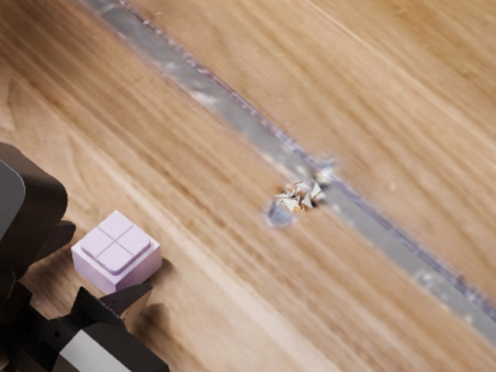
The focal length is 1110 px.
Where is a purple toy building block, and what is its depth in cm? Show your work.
Location: (127, 264)
Edges: (91, 281), (142, 231)
Size in pixels = √((142 - 91)² + (281 - 231)²) = 71 px
True size ≈ 3.7 cm
Distance = focal length × true size / size in pixels = 1110 × 3.7 / 71 = 57.8 cm
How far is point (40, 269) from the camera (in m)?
0.565
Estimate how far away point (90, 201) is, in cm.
59.1
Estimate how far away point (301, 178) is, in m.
0.600
